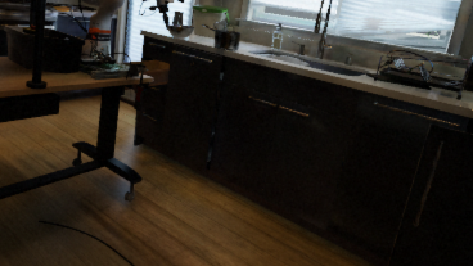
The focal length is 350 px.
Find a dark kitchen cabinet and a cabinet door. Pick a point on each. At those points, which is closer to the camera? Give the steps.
Dark kitchen cabinet: at (247, 143), depth: about 212.4 cm
Cabinet door: at (310, 150), depth: about 187.8 cm
Compare the depths: 187.8 < 212.4
Answer: cabinet door
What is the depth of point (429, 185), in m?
1.24
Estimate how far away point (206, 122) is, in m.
2.24
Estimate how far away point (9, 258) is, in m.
1.52
